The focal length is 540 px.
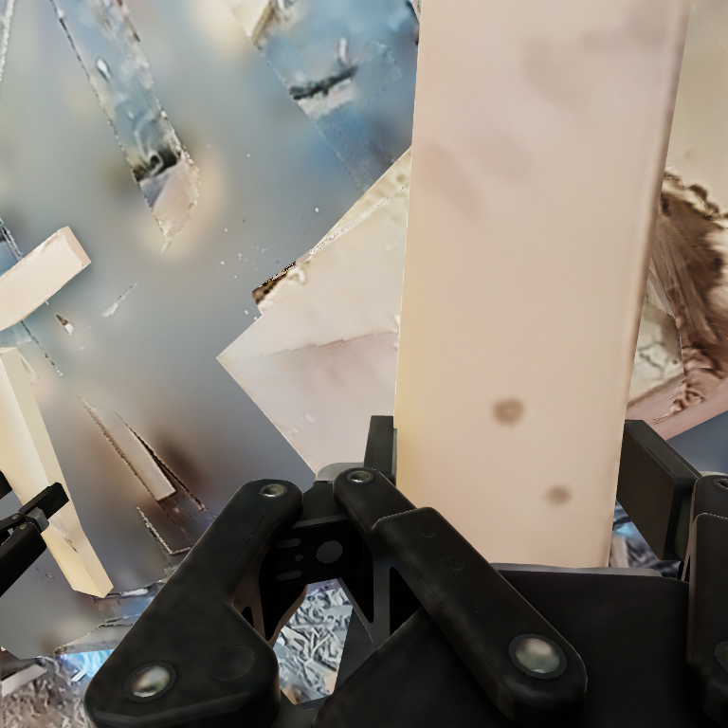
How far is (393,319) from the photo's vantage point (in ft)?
1.016

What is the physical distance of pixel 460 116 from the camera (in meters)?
0.127

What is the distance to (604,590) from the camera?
0.287 ft

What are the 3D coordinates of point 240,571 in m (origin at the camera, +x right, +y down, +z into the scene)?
(-0.021, 0.036, 0.092)

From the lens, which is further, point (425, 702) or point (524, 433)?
point (524, 433)

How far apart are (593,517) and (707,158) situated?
200mm

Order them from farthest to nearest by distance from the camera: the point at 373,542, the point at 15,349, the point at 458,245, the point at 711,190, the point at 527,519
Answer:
the point at 15,349
the point at 711,190
the point at 527,519
the point at 458,245
the point at 373,542

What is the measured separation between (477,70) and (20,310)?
0.536 metres

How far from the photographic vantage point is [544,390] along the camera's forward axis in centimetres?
14.6

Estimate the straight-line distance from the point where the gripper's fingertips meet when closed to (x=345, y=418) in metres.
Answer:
0.177

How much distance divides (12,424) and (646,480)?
1.559 feet

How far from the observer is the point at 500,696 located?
0.215 feet

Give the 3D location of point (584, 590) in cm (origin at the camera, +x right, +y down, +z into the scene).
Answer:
(3.6, 3.7, 8.8)

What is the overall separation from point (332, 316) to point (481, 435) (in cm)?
17.8

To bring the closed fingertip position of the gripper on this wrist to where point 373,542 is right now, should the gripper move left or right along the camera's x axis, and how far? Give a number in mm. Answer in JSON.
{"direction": "left", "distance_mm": 40}

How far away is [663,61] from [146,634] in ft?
0.503

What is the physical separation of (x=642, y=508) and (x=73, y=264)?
1.671 ft

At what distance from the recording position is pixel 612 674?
2.84 inches

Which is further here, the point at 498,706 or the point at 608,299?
the point at 608,299

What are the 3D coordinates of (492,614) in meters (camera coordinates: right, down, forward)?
(0.018, 0.035, 0.074)

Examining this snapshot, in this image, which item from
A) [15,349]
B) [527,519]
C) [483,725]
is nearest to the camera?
[483,725]

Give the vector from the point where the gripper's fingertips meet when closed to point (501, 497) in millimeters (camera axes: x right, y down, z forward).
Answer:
(-2, 16, -12)

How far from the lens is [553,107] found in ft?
0.412

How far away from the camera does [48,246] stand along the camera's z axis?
49.2 cm

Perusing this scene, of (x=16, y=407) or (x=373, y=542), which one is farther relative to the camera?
(x=16, y=407)

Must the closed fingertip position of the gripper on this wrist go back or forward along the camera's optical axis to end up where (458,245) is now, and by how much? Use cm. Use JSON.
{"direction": "back", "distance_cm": 3.2}

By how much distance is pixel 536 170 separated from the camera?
0.130 m
